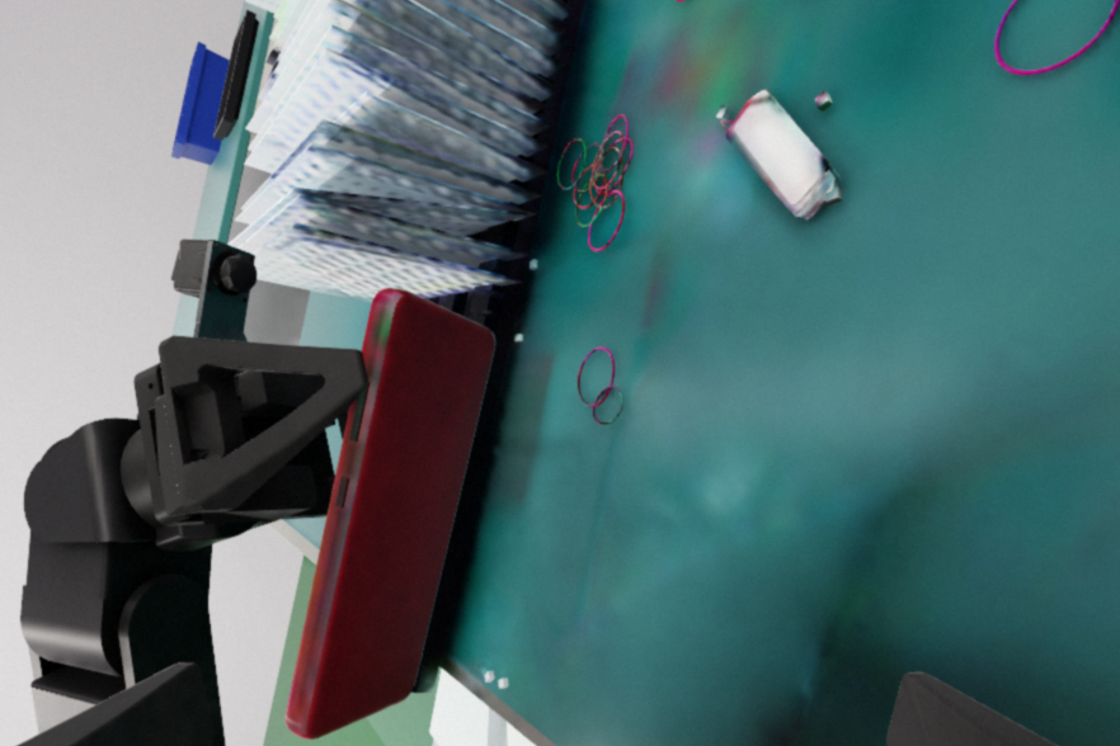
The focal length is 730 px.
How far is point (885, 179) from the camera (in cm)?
25.2
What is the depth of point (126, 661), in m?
0.330
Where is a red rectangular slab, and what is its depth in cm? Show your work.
Position in the image: (395, 429)
Edge pixels: (349, 724), (437, 304)
Span in pixels = √((437 − 349)² + (724 − 304)²) = 429 px
Actual span ≈ 16.9 cm
Depth = focal length × actual span ÷ span in pixels = 730 × 16.9 ÷ 429 = 28.8 cm
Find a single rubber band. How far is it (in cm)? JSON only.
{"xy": [1010, 70], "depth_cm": 22.0}
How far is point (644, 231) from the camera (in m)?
0.365
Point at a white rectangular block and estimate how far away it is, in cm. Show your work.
Position in the image: (787, 155)
Edge pixels: (760, 164), (800, 129)
Span in pixels = √((800 − 760)² + (164 − 129)²) = 53 px
Actual span ≈ 1.9 cm
Depth = focal length × actual span ÷ span in pixels = 730 × 1.9 ÷ 53 = 26.2 cm
